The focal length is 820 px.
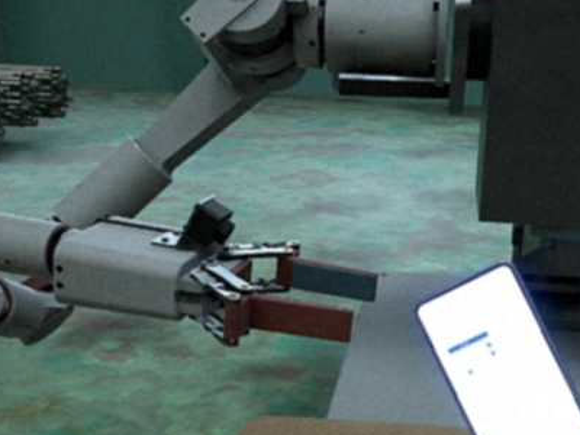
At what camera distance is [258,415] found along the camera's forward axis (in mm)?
1649

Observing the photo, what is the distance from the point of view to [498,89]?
31.18 inches

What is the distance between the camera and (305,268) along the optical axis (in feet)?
1.92

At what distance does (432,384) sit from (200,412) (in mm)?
859

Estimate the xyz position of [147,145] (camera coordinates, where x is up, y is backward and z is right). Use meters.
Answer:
(0.077, -0.950, -0.153)

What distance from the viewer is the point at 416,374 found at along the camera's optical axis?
929 mm

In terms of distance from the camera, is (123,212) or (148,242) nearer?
(148,242)

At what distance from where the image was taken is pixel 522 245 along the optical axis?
3.382 feet

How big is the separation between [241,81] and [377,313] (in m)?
0.37

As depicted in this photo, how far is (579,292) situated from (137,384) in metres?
1.05

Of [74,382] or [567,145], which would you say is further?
[74,382]

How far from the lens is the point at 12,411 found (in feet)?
5.56

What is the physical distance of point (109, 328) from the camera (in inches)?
82.71

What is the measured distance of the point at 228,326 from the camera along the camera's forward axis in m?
0.50

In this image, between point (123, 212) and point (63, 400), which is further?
point (63, 400)

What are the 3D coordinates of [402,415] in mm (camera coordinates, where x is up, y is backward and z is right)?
(-206, -836, 116)

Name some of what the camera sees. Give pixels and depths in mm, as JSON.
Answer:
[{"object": "smartphone", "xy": [506, 383], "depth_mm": 538}]

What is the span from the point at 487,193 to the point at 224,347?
1.26m
